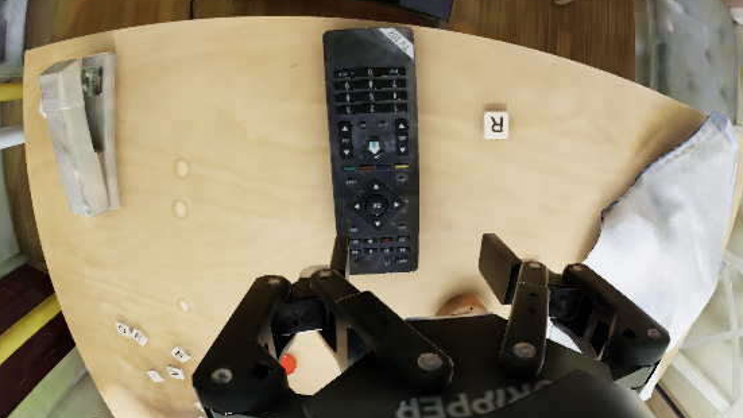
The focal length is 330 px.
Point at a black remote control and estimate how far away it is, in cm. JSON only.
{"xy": [359, 91], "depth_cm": 18.6}
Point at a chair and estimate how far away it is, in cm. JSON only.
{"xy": [673, 55], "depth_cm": 40.0}
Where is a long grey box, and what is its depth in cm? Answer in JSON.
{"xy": [91, 180], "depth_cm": 20.2}
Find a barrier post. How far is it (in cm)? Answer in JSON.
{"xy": [15, 93], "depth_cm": 71.0}
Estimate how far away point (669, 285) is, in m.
0.192
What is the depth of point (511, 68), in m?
0.202
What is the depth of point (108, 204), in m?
0.227
